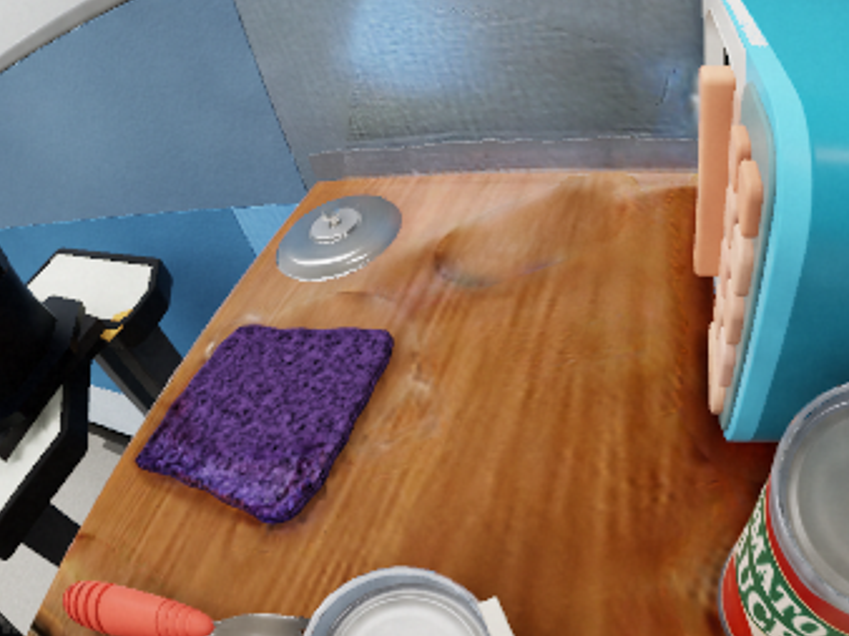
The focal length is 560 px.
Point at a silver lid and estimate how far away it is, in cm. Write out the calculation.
Location: (315, 235)
Edges: (278, 267), (396, 208)
Span in the image = √((396 − 278)² + (267 − 208)²) = 132 px
True span ≈ 9.0 cm
Distance = focal length × true span ÷ span in the image = 560 × 9.0 ÷ 132 = 38.2 cm
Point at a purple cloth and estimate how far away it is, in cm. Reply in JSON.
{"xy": [297, 398], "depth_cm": 26.3}
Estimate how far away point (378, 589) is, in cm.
17.0
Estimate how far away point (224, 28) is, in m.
0.362
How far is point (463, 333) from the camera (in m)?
0.286
